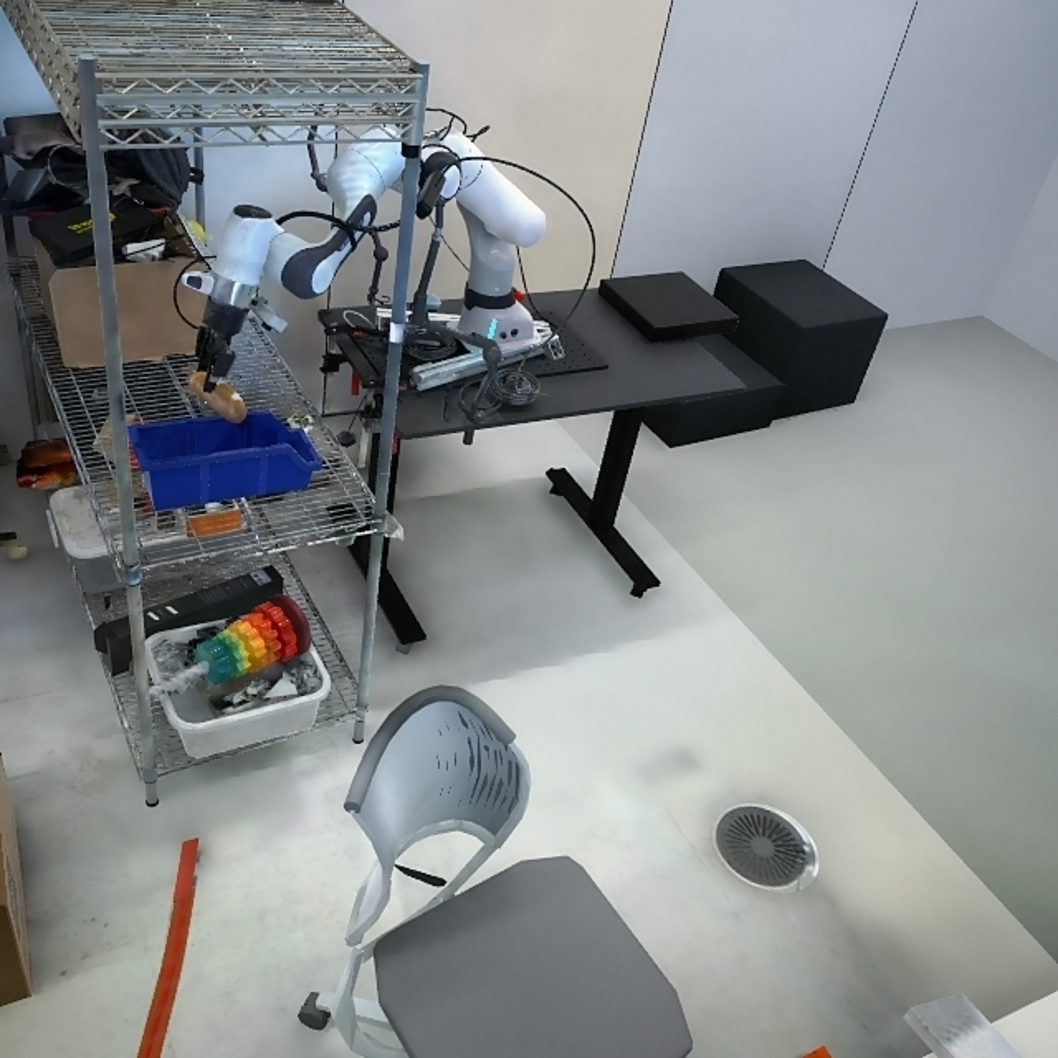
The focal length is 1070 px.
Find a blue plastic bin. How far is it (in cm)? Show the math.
Pixel: (161, 452)
Edge pixels: (140, 468), (312, 443)
Size in pixels = √((312 - 140)² + (468 - 443)²) = 174 px
Real size ≈ 37.0 cm
Depth = focal length · real size / size in pixels = 1070 · 37.0 / 174 = 227.5 cm
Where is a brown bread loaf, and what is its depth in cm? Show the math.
Pixel: (225, 394)
Edge pixels: (195, 371), (242, 419)
Size in pixels = √((242 - 195)² + (419 - 371)²) = 67 px
Real size ≈ 13.4 cm
Depth = focal length · real size / size in pixels = 1070 · 13.4 / 67 = 214.0 cm
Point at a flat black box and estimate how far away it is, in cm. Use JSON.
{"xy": [655, 300], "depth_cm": 308.6}
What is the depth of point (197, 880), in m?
2.307
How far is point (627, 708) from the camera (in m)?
2.904
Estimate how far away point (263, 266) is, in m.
2.033
